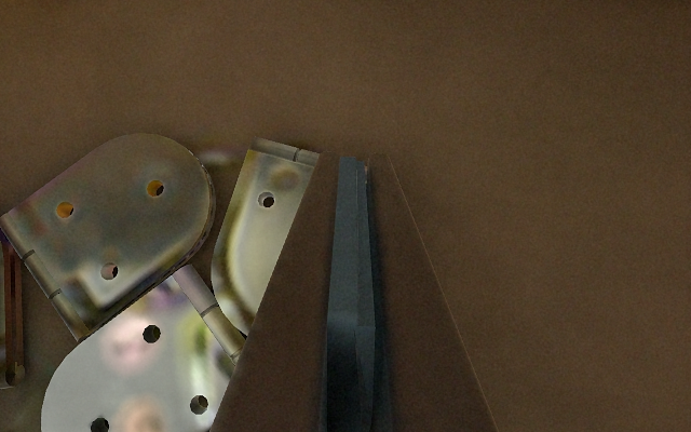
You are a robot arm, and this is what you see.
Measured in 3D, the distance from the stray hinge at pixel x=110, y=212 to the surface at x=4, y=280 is 1 inch.
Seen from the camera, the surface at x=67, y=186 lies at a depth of 3 inches.
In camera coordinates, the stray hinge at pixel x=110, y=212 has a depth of 3 inches.
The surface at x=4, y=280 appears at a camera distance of 3 inches.
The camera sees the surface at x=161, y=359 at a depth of 3 inches.
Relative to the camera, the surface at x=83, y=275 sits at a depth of 3 inches.
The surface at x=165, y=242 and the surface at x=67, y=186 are 1 inch apart.
